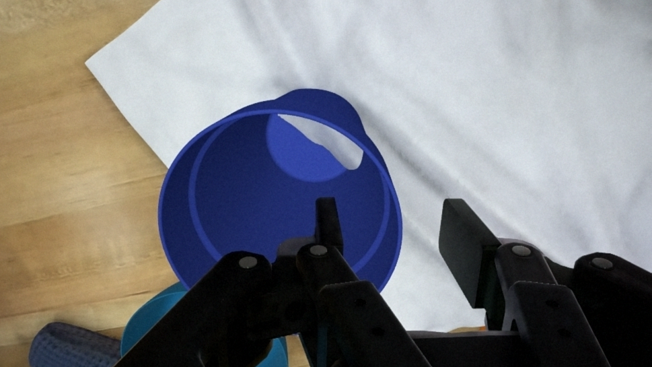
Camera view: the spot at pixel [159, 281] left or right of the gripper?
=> left
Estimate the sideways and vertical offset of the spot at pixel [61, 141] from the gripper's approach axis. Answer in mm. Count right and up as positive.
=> -204, -17
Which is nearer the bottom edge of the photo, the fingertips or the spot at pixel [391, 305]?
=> the spot at pixel [391, 305]
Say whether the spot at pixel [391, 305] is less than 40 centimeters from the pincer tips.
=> yes
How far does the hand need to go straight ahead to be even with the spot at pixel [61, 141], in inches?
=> 6.6
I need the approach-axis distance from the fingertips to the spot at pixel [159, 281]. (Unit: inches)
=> 6.2
